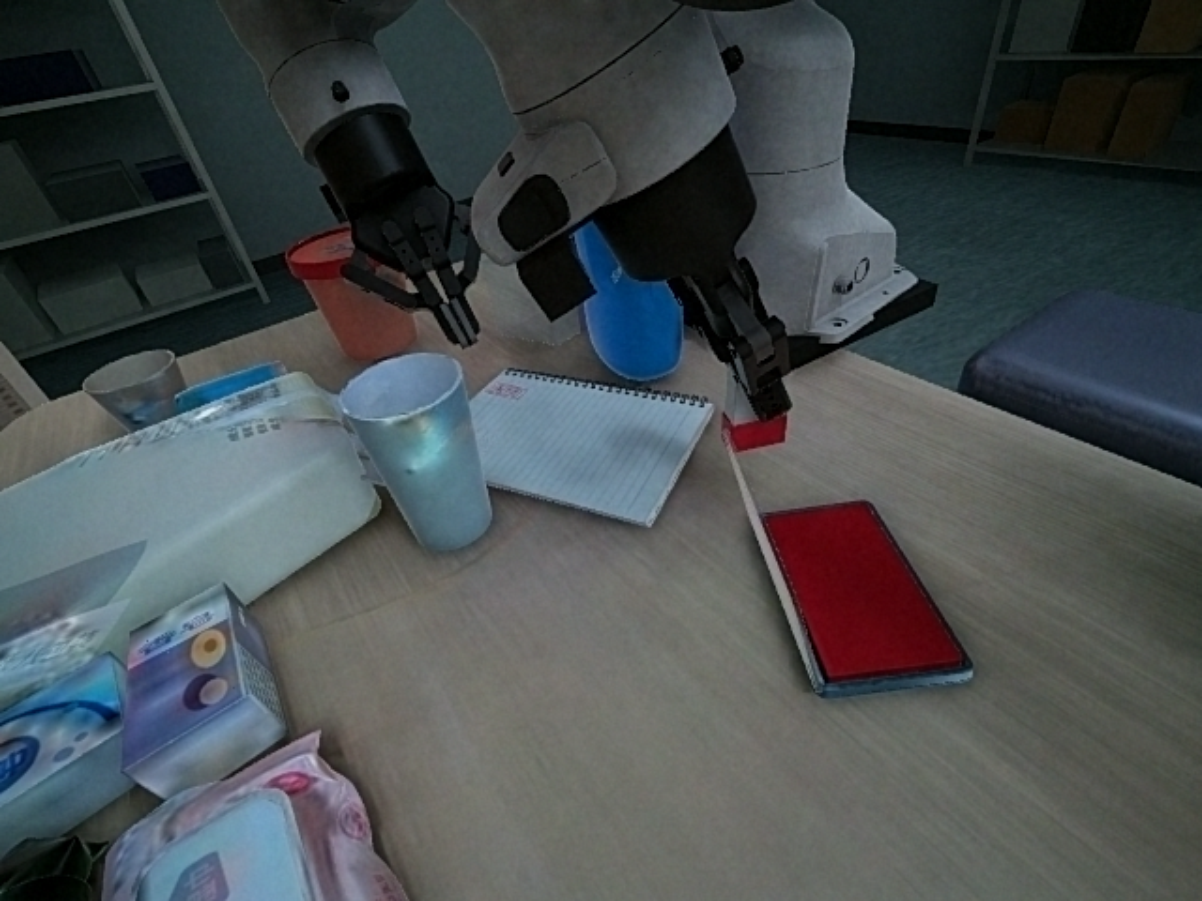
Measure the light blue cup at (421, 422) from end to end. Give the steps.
Physical size ≈ 13.1 cm
Edge pixels: (385, 360), (484, 530)
Size in the image = √((484 - 385)² + (530 - 360)²) = 197 px
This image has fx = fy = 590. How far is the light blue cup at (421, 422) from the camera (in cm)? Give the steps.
Depth = focal length × physical size / size in the image = 590 × 13.1 / 197 = 39.2 cm
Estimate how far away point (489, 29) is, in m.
0.222
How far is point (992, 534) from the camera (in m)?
0.364
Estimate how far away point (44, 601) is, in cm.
31.4
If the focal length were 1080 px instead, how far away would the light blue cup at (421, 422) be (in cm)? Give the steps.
Depth = focal length × physical size / size in the image = 1080 × 13.1 / 197 = 71.8 cm
